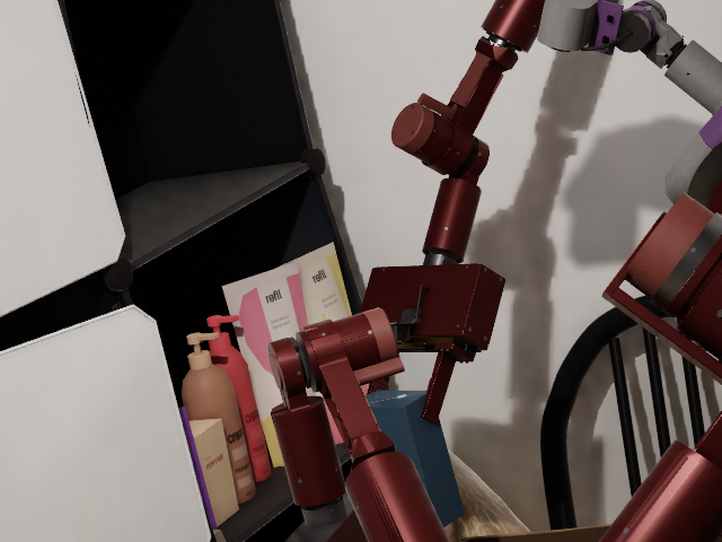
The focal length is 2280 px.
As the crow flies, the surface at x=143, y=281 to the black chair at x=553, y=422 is 0.6m.
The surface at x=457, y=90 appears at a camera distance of 2.5m.
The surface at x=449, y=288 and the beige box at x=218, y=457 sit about 0.4m from each other.
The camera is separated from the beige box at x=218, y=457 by 2.6m.
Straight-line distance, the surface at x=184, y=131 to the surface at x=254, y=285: 0.3m.
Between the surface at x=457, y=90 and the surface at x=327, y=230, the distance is 0.4m.
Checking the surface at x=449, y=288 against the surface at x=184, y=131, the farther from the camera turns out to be the surface at x=184, y=131.
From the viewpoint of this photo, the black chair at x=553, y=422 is 2.8m away.
